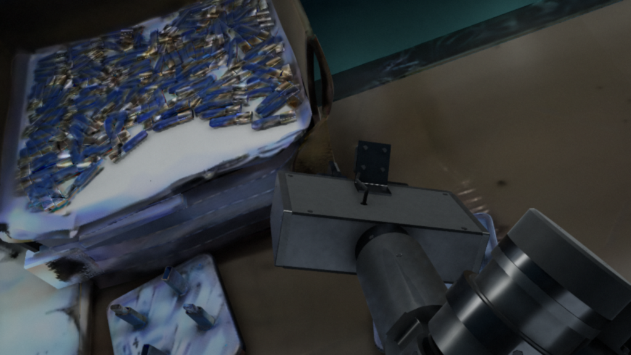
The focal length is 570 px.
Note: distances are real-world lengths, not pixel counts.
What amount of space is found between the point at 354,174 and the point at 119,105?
0.311 metres

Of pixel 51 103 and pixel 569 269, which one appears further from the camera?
pixel 51 103

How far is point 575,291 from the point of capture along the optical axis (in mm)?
232

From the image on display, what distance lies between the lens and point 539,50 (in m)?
0.774

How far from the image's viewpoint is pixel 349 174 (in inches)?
29.64

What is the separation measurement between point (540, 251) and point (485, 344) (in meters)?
0.045

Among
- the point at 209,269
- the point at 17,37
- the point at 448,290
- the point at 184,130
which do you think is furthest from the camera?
the point at 17,37

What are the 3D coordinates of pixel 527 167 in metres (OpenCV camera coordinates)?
(0.251, -0.012, 0.682)

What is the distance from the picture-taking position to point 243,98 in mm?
662

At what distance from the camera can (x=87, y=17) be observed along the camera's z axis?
81.1 cm

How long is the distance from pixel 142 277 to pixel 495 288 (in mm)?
594

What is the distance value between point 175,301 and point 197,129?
21.4cm

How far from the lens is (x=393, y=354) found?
30.8 cm

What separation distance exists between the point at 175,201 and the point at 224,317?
15.0 centimetres

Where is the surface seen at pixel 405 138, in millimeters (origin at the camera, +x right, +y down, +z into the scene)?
(119, -51, 758)

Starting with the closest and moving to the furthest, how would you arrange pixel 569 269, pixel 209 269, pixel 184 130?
1. pixel 569 269
2. pixel 184 130
3. pixel 209 269

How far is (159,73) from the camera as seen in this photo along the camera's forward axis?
0.743 metres

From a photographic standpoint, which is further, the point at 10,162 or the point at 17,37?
the point at 17,37

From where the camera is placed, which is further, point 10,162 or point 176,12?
point 176,12

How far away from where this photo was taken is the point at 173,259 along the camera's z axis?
73.4 centimetres

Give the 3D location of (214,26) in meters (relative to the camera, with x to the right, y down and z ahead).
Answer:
(-0.133, -0.198, 0.756)

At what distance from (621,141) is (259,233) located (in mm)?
447

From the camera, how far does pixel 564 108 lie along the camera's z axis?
28.03 inches
